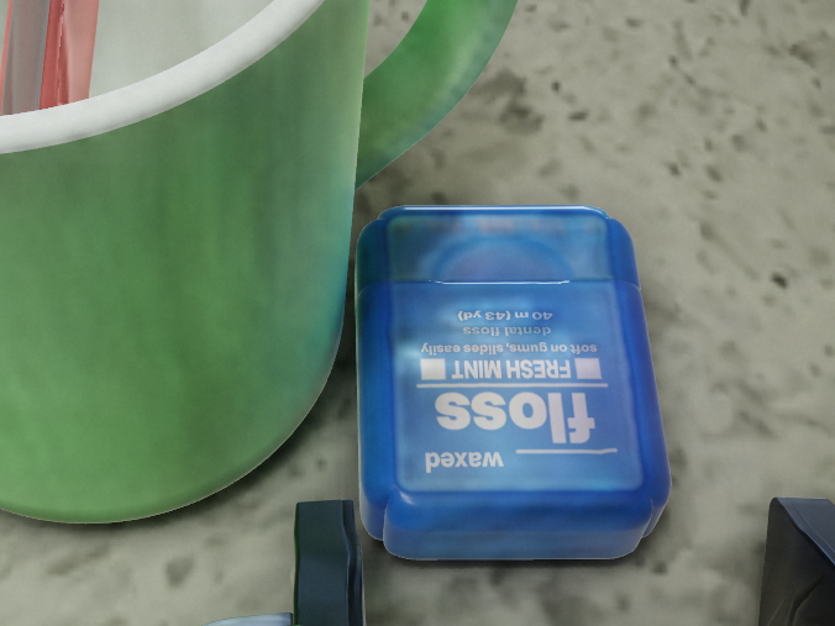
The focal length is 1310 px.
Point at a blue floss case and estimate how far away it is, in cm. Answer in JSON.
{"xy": [539, 406], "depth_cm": 17.4}
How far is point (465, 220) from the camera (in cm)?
19.1
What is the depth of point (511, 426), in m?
0.17
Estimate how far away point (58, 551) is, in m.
0.18
